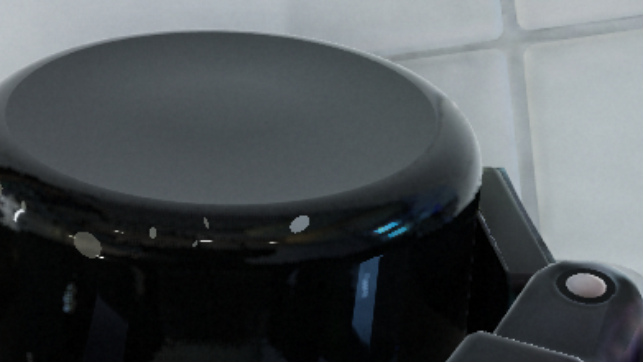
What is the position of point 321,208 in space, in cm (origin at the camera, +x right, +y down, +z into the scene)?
(0.0, 0.3, 12.8)

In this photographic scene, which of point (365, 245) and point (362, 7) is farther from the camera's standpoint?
point (362, 7)

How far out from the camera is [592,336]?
118 millimetres

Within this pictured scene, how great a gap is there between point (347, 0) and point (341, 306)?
94mm

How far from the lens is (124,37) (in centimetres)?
17.4

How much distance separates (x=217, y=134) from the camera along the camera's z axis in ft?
0.47

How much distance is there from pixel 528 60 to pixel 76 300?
0.11 m

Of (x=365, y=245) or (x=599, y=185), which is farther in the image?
(x=599, y=185)

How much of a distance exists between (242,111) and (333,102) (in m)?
0.01

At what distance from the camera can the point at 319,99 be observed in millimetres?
157

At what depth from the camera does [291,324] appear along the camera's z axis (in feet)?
0.42

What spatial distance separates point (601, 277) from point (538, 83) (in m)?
0.09

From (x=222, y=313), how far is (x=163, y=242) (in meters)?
0.01

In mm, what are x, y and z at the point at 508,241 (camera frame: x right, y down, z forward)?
(23, 7, 144)

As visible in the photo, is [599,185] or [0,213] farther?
[599,185]

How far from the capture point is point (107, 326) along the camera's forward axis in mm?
128

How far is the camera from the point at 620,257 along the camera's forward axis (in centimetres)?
23.2

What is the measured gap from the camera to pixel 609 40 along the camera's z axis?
211 millimetres

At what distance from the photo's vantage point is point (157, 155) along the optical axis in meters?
0.14

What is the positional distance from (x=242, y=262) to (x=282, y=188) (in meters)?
0.01

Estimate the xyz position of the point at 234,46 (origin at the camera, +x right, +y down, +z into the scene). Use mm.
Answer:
(-13, -21, 173)
